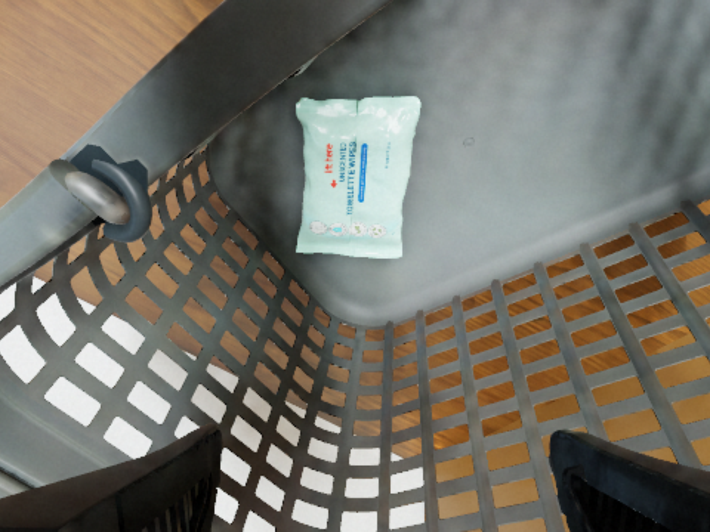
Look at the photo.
What's the camera depth reading for the grey plastic basket near x=518, y=126? Answer in millimeters.
Answer:
about 342 millimetres
Less than 200 millimetres between the lens and point x=429, y=42?
Answer:
no
Pick the nearer of point x=562, y=183 and point x=52, y=432.
Answer:
point x=52, y=432
How far is the grey plastic basket near x=518, y=126 to point x=102, y=203? Answer in millimeters.
Answer:
about 302 millimetres
Is point x=250, y=384 nearer to the point the photo was taken from than point x=102, y=203?
Answer:
no
